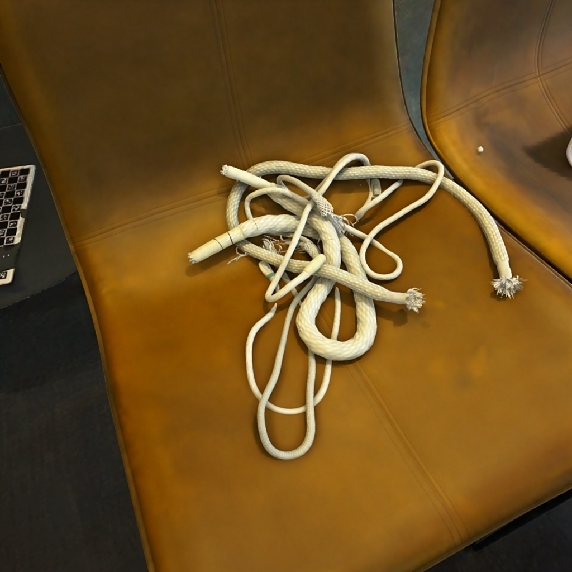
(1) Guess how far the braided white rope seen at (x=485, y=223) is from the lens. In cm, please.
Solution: 47.9 centimeters
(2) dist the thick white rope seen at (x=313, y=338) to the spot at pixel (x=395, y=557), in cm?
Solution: 18.9 centimeters
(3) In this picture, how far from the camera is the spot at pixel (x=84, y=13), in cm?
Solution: 35.9 centimeters
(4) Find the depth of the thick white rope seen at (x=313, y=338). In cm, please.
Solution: 43.3 centimeters
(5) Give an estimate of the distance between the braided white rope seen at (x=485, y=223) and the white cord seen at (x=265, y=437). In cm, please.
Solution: 31.6 centimeters
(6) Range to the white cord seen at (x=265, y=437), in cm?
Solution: 38.1 centimeters
